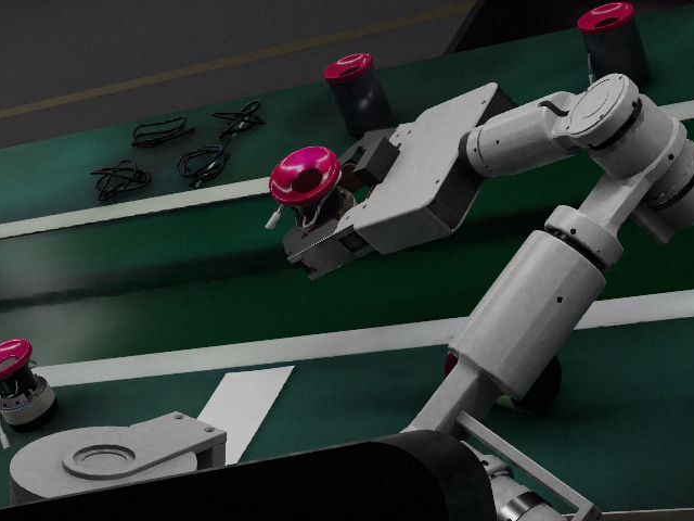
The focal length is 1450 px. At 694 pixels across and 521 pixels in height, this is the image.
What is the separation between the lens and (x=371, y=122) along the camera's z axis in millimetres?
2143

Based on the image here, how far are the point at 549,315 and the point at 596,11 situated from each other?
3.102 feet

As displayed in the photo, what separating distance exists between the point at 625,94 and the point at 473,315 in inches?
8.24

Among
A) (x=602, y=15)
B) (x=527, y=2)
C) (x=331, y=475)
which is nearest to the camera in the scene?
(x=331, y=475)

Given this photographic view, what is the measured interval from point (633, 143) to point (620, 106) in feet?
0.11

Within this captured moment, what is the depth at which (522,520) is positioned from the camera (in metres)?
1.06

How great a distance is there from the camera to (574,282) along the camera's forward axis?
112.8cm

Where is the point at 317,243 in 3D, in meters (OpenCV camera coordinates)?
(-0.029, -0.016, 1.408)

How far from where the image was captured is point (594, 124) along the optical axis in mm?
1128

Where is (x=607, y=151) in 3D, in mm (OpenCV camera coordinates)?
(207, -87, 1146)

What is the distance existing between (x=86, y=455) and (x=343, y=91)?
1.36 meters

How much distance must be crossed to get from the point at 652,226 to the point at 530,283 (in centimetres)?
12.7

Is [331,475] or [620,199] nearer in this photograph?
[331,475]

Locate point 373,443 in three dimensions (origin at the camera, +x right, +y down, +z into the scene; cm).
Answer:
(0.7, 4.5, 35.5)

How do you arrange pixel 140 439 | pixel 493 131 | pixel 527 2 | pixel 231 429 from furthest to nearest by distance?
pixel 527 2
pixel 231 429
pixel 493 131
pixel 140 439

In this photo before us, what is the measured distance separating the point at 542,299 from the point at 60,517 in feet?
2.54

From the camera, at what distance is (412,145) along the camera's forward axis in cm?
137.5

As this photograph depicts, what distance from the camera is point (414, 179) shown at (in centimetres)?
131.2

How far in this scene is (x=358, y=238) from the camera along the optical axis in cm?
138.2

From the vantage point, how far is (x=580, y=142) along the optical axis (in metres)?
1.15

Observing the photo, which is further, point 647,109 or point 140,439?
point 647,109

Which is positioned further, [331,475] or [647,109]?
[647,109]

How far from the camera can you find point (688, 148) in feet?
3.80
